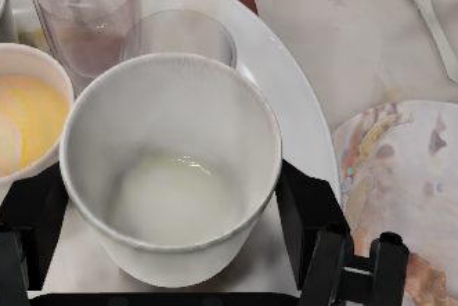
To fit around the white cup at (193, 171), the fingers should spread 7.2 cm.
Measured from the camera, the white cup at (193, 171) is 25.3 cm away.
